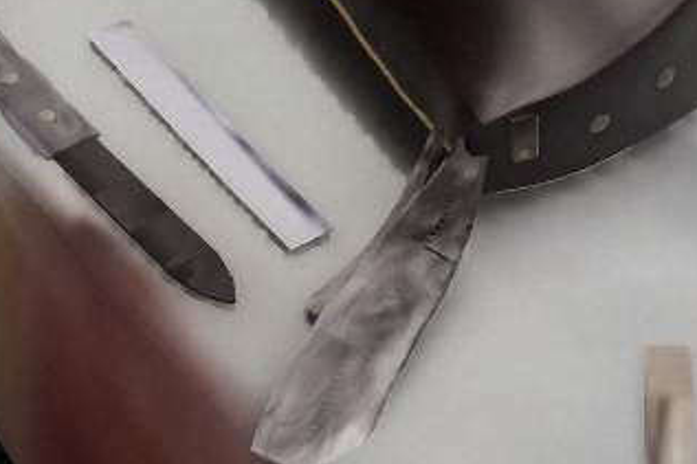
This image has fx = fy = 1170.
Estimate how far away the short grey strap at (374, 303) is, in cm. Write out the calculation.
True size ≈ 4.0 cm
Edge pixels: (343, 287), (424, 329)
Apparent size = √((424 - 343)² + (329 - 287)²) = 91 px
Distance = focal length · true size / apparent size = 1170 · 4.0 / 91 = 51.4 cm
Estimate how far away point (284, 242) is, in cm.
55.2
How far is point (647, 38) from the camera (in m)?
0.546
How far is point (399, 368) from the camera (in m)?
0.496
